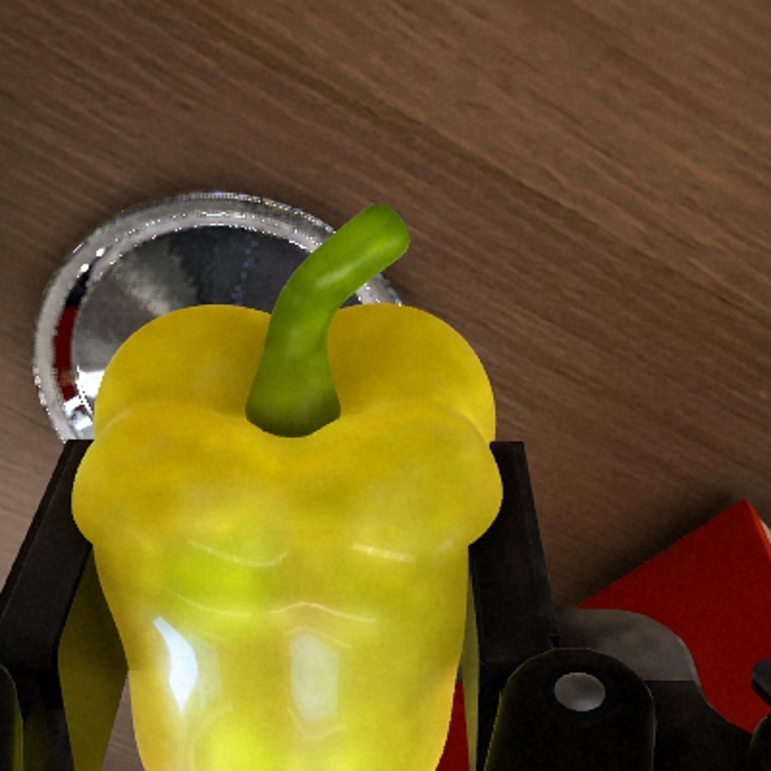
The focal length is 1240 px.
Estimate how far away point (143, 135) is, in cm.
29.0
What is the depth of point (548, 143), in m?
0.290
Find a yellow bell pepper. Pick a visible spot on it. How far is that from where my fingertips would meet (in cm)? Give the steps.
Where the fingertips would meet: pixel (297, 502), depth ≈ 14.5 cm
Yellow bell pepper: pixel (286, 559), depth ≈ 11.7 cm
Forward = object depth - fingertip depth = 11.7 - 14.5 = -2.8 cm
Right of the fingertips ≈ 0.1 cm
Down from the fingertips ≈ 0.3 cm
Straight-line distance = sqrt(forward^2 + right^2 + down^2) = sqrt((-2.8)^2 + 0.1^2 + 0.3^2) = 2.8 cm
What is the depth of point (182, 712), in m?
0.131
